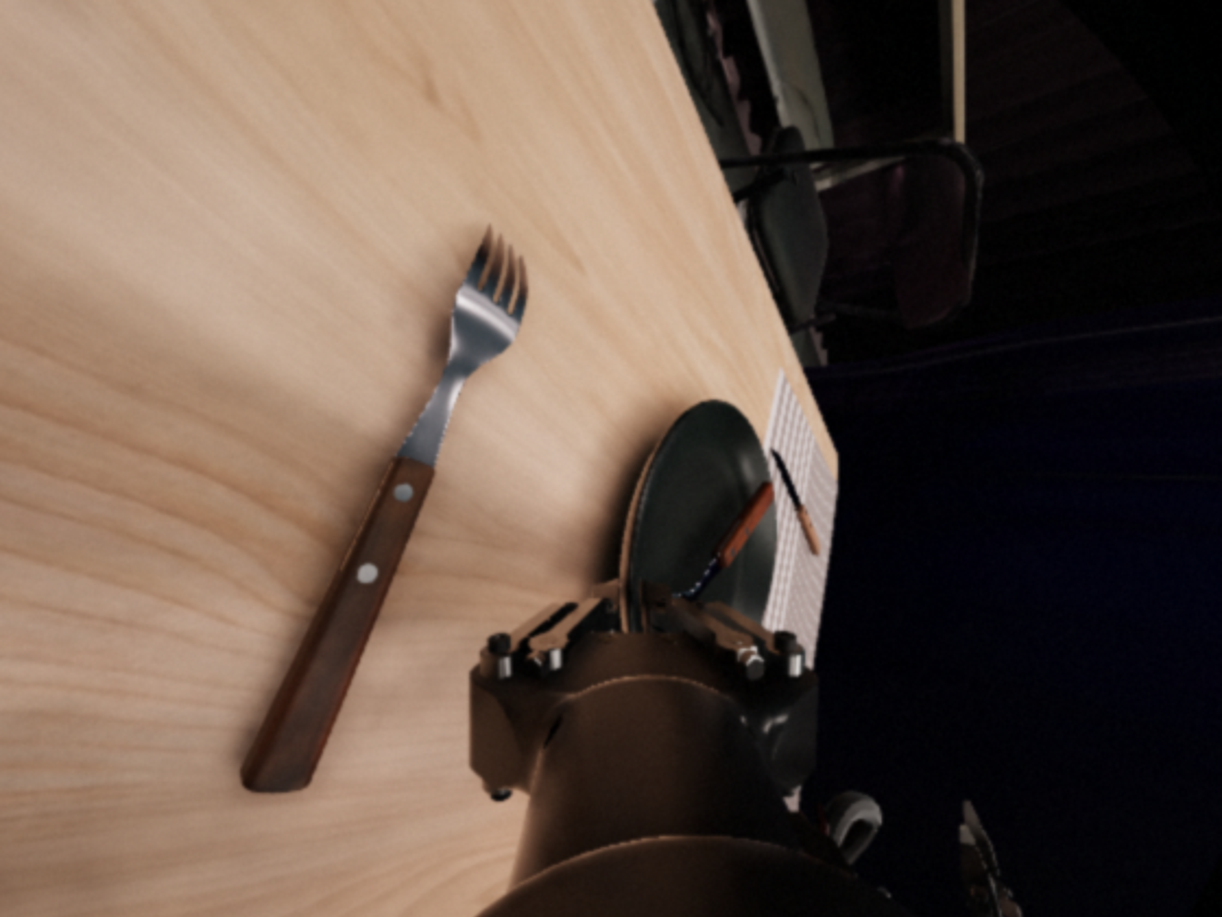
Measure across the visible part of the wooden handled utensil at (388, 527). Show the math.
True size ≈ 18.9 cm
Endpoints: (268, 792), (514, 252)
Apparent size = √((514 − 268)² + (792 − 252)²) = 593 px
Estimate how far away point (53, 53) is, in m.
0.096
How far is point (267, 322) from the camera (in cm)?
12.6
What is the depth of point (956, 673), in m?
1.099
